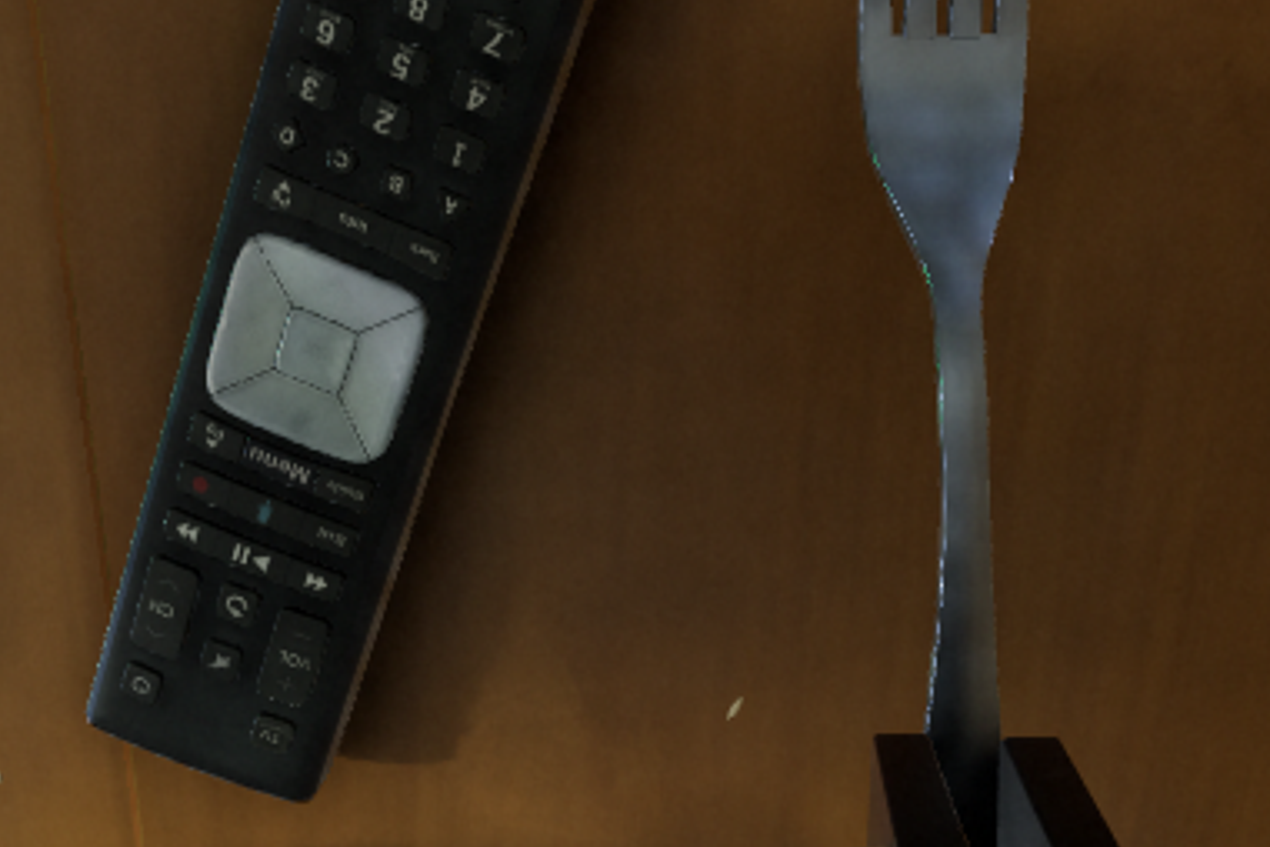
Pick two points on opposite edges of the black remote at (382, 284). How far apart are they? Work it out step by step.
Real size ≈ 4.8 cm
Opposite edges: (216, 229), (482, 318)
Apparent size = sqrt((482 - 216)^2 + (318 - 229)^2) = 280 px
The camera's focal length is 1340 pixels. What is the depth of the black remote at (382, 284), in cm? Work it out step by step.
Distance from the camera = focal length * real size / apparent size = 1340 * 4.8 / 280 = 23.0 cm
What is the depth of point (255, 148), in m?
0.23
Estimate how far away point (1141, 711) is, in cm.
29.0
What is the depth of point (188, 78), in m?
0.25
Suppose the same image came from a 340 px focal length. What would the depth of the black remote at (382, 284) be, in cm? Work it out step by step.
Distance from the camera = focal length * real size / apparent size = 340 * 4.8 / 280 = 5.8 cm
